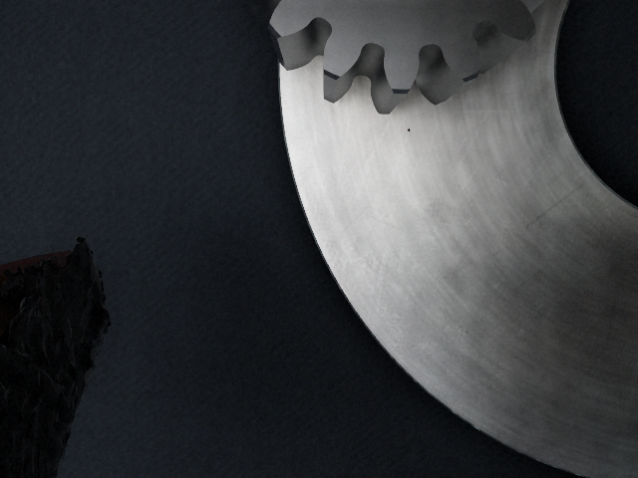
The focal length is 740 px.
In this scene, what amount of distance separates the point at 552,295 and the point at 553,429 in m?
0.022

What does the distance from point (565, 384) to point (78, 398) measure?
0.265 ft

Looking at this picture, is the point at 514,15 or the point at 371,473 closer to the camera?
the point at 514,15

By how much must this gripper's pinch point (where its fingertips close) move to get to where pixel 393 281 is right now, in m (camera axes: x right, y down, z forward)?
(0.003, -0.002, 0.037)

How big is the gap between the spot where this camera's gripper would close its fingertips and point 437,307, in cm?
3.9

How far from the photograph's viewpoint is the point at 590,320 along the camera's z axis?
0.118 metres

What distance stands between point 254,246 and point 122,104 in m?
0.032

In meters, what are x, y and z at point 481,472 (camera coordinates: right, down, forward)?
(0.028, 0.040, 0.128)

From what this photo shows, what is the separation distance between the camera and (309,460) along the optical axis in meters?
0.128

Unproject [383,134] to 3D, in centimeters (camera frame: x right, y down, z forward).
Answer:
(1.0, -1.6, 11.6)

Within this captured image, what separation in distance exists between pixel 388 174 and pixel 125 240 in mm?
46

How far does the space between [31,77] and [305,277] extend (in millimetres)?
57

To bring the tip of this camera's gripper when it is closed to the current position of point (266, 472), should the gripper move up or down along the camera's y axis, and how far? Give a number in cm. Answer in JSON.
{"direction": "down", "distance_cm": 3.2}

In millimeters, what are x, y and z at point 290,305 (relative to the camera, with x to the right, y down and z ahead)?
(-5, 11, 126)

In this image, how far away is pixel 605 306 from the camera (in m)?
0.118

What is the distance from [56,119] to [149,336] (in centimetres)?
4.0

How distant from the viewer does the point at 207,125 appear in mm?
124

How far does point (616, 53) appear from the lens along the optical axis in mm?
123

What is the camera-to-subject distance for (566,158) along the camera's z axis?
11.6 centimetres

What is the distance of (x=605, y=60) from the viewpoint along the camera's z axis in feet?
0.404

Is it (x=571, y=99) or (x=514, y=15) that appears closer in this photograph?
(x=514, y=15)

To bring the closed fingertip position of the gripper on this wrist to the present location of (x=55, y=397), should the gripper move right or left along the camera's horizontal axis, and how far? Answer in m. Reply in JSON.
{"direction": "left", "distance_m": 0.029}

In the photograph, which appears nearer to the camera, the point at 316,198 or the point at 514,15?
the point at 514,15

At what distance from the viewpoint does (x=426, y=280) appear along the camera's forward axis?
0.118 m

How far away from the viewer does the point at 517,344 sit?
118 millimetres
